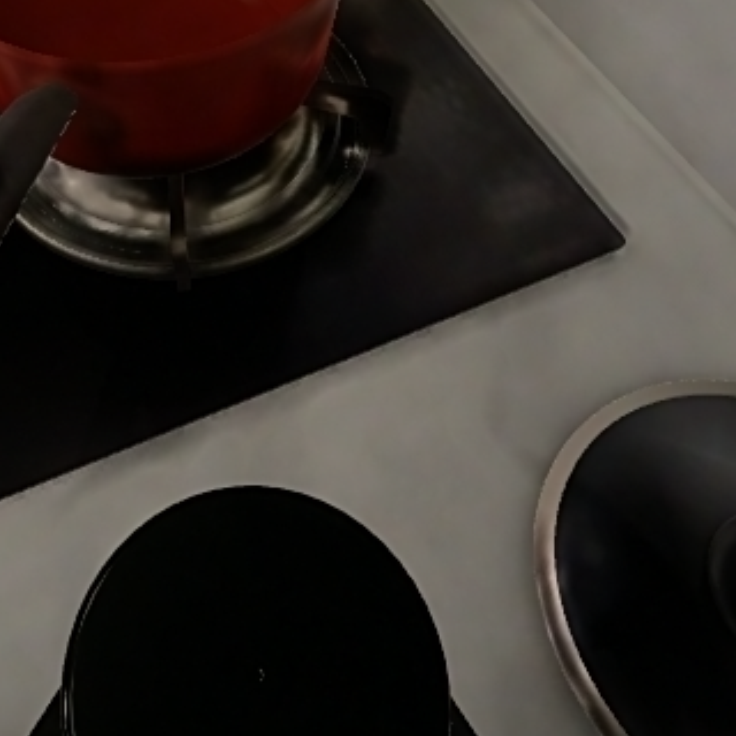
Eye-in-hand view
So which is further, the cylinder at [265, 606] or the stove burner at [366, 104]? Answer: Probably the stove burner.
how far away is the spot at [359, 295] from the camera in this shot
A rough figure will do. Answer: That's 38 centimetres.
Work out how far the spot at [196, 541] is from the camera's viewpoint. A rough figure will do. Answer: It's roughly 6 centimetres from the lens.
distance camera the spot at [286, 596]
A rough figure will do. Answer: Roughly 6 centimetres.
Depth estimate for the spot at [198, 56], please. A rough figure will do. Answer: Around 25 centimetres.
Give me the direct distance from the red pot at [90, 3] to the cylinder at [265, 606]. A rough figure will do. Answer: My estimate is 41 centimetres.
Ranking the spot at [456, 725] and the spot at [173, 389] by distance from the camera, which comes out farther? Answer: The spot at [173, 389] is more distant.
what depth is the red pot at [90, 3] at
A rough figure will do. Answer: Its depth is about 37 centimetres.
